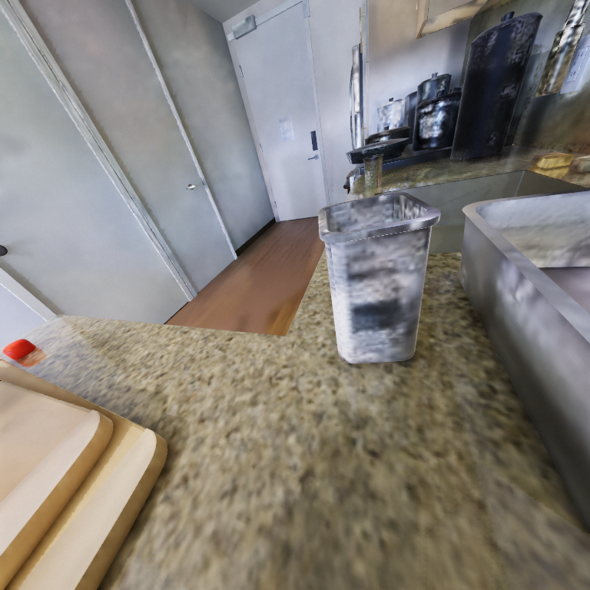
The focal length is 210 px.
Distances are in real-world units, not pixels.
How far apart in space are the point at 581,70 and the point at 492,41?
0.25 meters

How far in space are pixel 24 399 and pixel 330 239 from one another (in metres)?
0.35

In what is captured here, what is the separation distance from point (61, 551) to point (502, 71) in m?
1.29

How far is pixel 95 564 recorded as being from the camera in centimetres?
12.0

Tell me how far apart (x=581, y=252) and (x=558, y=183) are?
0.41 m

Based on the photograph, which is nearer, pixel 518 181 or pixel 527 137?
pixel 518 181

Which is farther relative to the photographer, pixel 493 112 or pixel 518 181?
pixel 493 112

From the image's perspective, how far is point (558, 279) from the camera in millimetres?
225

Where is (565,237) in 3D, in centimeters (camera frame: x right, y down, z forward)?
(29.6, -6.3, 22.4)

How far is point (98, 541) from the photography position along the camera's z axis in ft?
0.41

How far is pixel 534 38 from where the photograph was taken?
0.62 m

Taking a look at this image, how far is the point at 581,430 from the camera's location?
101mm

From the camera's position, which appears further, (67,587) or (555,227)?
(555,227)

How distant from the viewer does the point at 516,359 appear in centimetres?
15.1

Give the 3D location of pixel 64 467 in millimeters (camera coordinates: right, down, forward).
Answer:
(-166, 125, 148)

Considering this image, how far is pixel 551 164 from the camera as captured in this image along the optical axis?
1.693 ft

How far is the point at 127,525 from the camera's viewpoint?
0.14 meters
